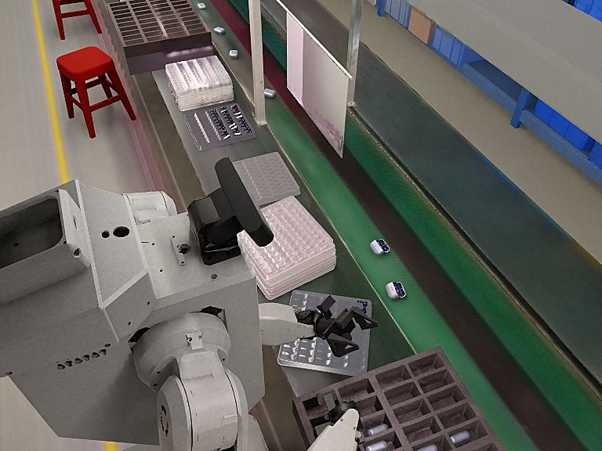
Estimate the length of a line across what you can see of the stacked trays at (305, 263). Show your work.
Actual span ≈ 24.9 cm
Edge pixels: (267, 284), (334, 248)
Apparent span = sqrt((334 - 267)^2 + (284 - 248)^2) = 76 px
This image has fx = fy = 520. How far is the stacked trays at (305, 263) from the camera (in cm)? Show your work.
Depth = focal length * actual span / apparent span = 520 * 24.9 / 76 = 170.4 cm
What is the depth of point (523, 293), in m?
1.682
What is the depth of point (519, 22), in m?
0.501
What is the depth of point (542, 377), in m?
1.476
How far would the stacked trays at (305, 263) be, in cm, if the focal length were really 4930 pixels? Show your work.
Depth = focal length * actual span / apparent span = 4930 * 24.9 / 76 = 1615.2 cm
